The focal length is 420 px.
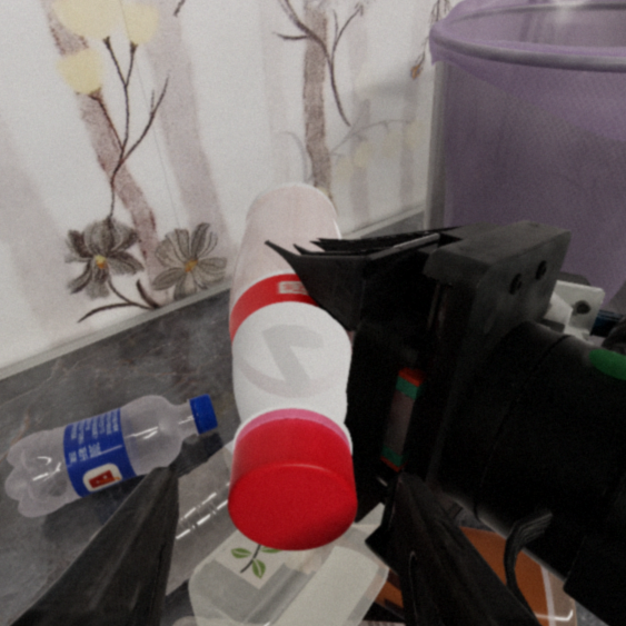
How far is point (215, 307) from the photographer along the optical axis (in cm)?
51.3

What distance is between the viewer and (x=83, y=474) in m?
0.32

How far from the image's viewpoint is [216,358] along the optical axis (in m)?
0.45

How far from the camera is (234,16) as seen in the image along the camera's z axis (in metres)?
0.41

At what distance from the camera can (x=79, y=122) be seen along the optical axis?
382mm

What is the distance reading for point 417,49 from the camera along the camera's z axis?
0.56 meters

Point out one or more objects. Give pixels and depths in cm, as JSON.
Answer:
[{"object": "plastic bottle", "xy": [142, 438], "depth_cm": 32.7}]

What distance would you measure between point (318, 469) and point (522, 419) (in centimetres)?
5.0

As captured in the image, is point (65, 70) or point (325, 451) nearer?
point (325, 451)

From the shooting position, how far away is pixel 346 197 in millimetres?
631

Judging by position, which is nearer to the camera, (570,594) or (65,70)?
(570,594)

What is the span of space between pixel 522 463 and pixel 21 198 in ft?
1.54

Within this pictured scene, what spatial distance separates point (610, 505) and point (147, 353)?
44.1 cm

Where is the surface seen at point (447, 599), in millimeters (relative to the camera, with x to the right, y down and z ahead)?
(20, 43, 72)

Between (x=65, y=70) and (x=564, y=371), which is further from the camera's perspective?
(x=65, y=70)

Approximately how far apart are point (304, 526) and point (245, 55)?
0.48m

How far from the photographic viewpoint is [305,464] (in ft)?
0.31

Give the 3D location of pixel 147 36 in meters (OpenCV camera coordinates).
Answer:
(-0.165, -0.274, 0.372)
